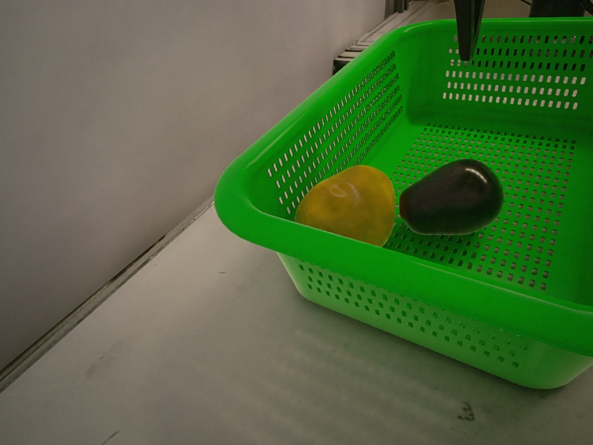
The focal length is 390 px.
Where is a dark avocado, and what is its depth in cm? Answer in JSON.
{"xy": [457, 188], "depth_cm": 27.3}
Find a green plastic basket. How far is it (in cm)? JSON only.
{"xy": [543, 356], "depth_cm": 18.4}
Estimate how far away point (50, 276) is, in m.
0.35
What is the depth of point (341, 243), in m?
0.19
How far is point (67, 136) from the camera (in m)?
0.32
